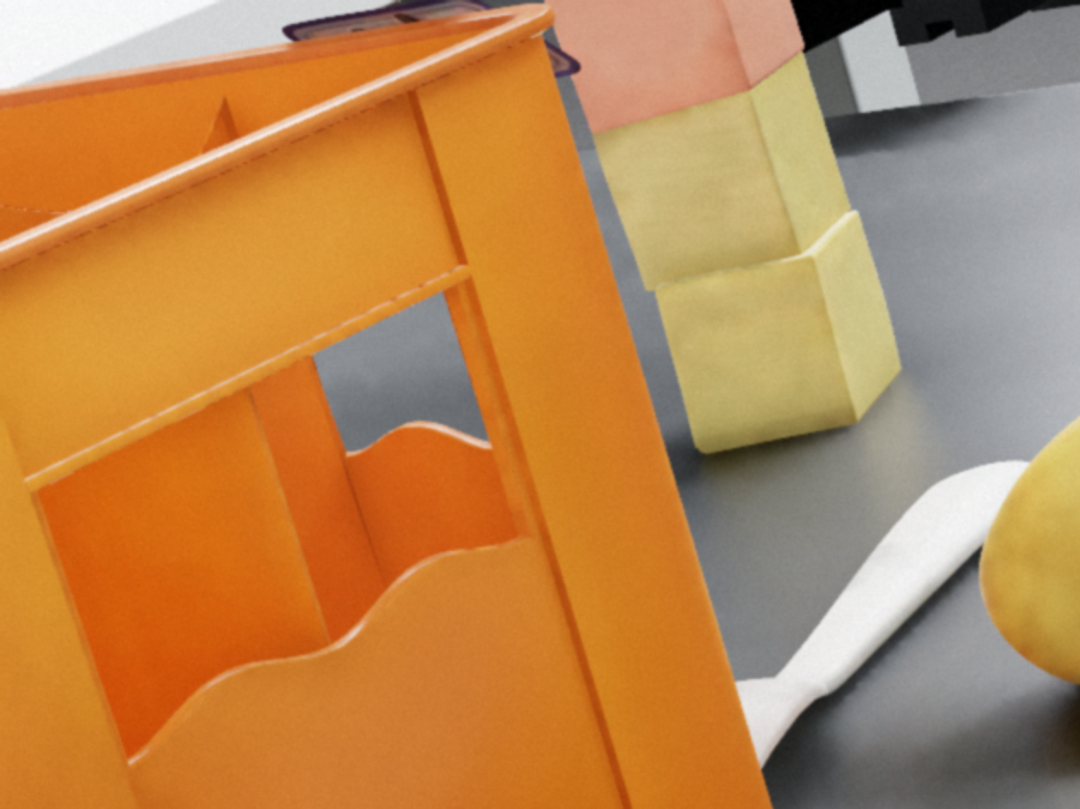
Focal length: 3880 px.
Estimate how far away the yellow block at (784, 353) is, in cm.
77.2
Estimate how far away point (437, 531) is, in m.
0.53
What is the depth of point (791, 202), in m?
0.75
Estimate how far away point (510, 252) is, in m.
0.47
